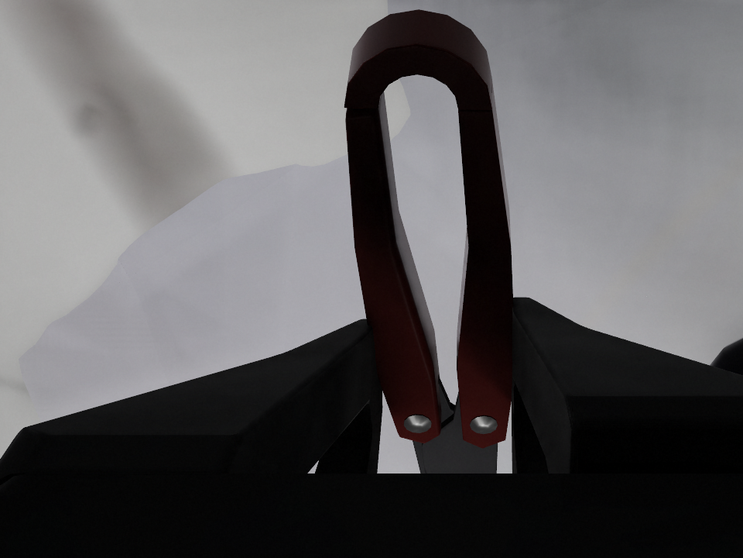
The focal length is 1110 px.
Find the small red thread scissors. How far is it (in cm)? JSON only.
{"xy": [422, 49], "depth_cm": 12.3}
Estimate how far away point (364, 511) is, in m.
0.080
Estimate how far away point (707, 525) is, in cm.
7.9
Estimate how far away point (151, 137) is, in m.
0.227
